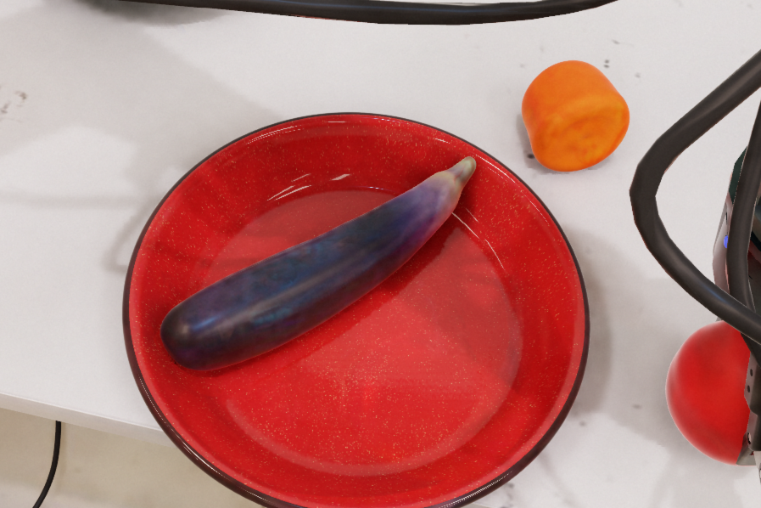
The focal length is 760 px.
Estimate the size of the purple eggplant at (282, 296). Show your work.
True span ≈ 17.8 cm
Opposite edges: (169, 353), (453, 211)
Span in the image = √((453 - 169)² + (353 - 211)²) = 318 px
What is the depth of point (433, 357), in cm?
42.5
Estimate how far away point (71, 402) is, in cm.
39.7
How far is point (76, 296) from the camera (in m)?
0.426
